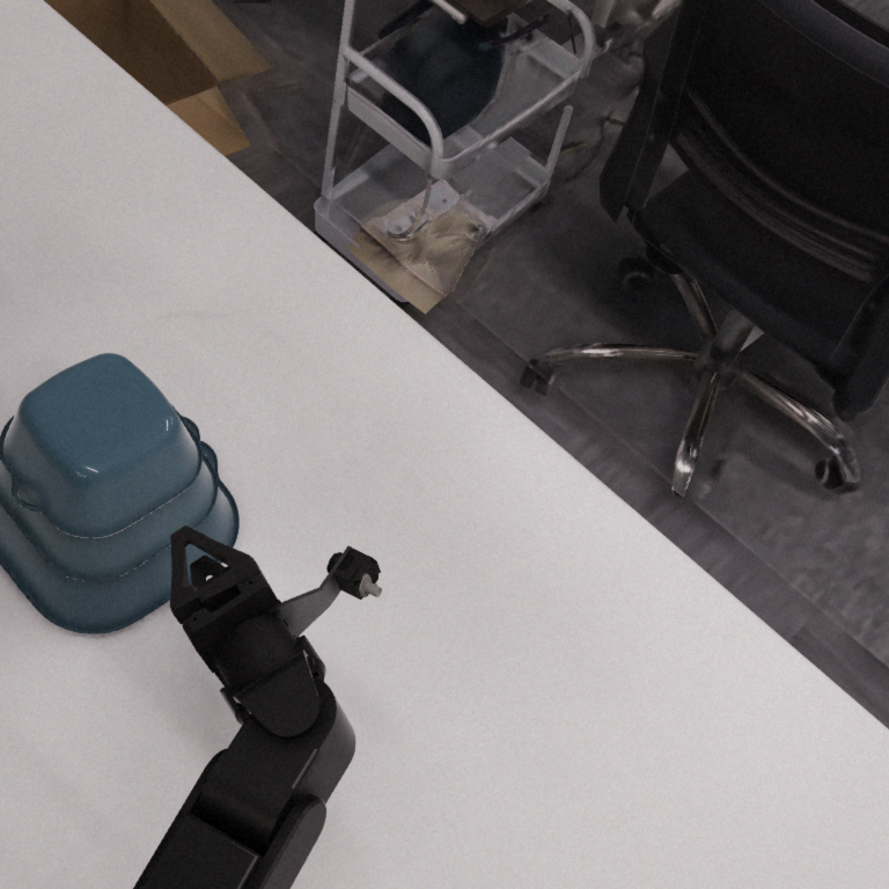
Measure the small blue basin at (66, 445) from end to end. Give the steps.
Real size ~ 15.4 cm
Opposite edges: (16, 502), (168, 400)
Size in pixels = sqrt((168 - 16)**2 + (502 - 400)**2) = 183 px
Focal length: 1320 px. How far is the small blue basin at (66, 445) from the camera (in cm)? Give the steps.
Depth = focal length * real size / size in pixels = 1320 * 15.4 / 183 = 111.1 cm
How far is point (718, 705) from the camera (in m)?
1.195
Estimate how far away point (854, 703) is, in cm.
121.0
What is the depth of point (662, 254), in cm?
205.1
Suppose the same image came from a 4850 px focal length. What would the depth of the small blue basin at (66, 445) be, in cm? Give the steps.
Depth = focal length * real size / size in pixels = 4850 * 15.4 / 183 = 408.1 cm
